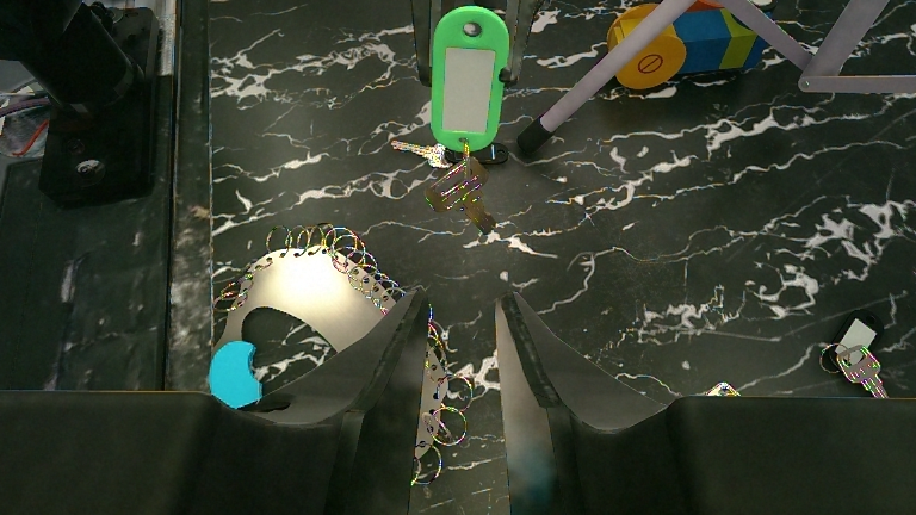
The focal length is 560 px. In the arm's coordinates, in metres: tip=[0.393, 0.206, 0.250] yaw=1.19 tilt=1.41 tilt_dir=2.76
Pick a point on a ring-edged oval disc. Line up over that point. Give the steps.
Ring-edged oval disc: at (314, 280)
Going straight down, the gripper lands at: (470, 437)
Gap right in the image ≈ -0.105 m
Gap up in the image ≈ 0.101 m
Image right, in the arm's axes = (cos(yaw), sin(yaw)) = (cos(1.19), sin(1.19)) = (0.372, 0.928)
Image up, in the arm's axes = (-sin(yaw), cos(yaw)) = (-0.928, 0.372)
Move = gap right * image right + gap up * image up = -0.105 * (0.372, 0.928) + 0.101 * (-0.928, 0.372) = (-0.133, -0.060) m
New position = tip + move = (0.393, 0.206) + (-0.133, -0.060) = (0.260, 0.146) m
Length of the move = sqrt((-0.133)^2 + (-0.060)^2) = 0.146 m
Lined up before moving (within 0.02 m)? 0.146 >= 0.02, so no
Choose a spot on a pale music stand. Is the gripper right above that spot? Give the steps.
Pale music stand: at (850, 31)
Going straight down, the gripper lands at: (470, 437)
Gap right in the image ≈ 0.243 m
Gap up in the image ≈ 0.234 m
Image right, in the arm's axes = (cos(yaw), sin(yaw)) = (cos(1.19), sin(1.19)) = (0.372, 0.928)
Image up, in the arm's axes = (-sin(yaw), cos(yaw)) = (-0.928, 0.372)
Move = gap right * image right + gap up * image up = 0.243 * (0.372, 0.928) + 0.234 * (-0.928, 0.372) = (-0.127, 0.313) m
New position = tip + move = (0.393, 0.206) + (-0.127, 0.313) = (0.266, 0.519) m
Length of the move = sqrt((-0.127)^2 + 0.313^2) = 0.338 m
Lined up (within 0.02 m)? 0.338 >= 0.02, so no
